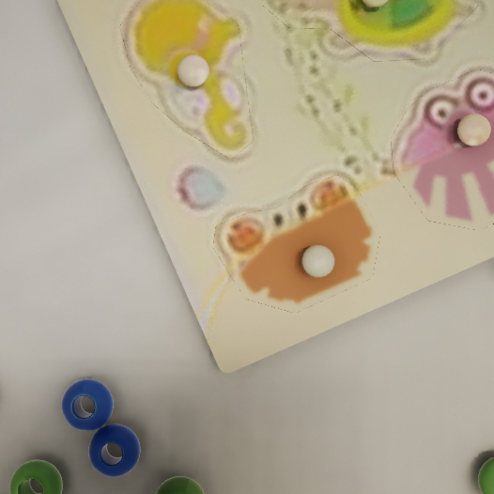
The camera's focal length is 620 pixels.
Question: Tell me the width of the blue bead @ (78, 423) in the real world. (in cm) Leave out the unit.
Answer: 2

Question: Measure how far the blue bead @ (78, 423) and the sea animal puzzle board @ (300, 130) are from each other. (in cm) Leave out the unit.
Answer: 14

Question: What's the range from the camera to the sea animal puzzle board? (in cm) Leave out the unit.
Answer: 24

